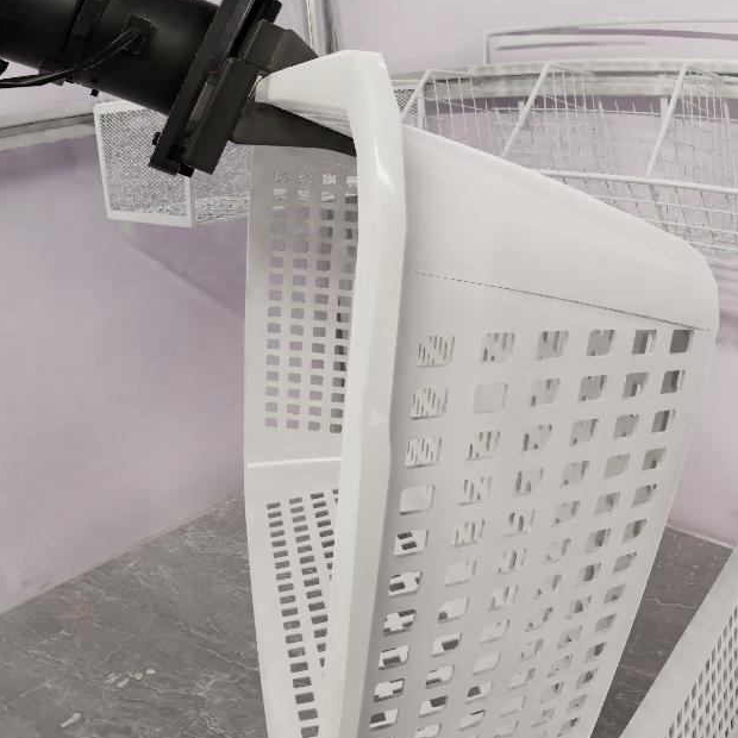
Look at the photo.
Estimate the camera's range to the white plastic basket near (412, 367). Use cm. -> 14.2 cm
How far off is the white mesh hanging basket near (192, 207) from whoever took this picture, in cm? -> 53.7 cm
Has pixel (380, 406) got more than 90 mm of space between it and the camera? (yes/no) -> yes
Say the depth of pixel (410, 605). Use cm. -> 16.2 cm
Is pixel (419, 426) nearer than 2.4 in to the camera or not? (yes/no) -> no
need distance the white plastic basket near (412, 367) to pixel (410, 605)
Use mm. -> 55 mm
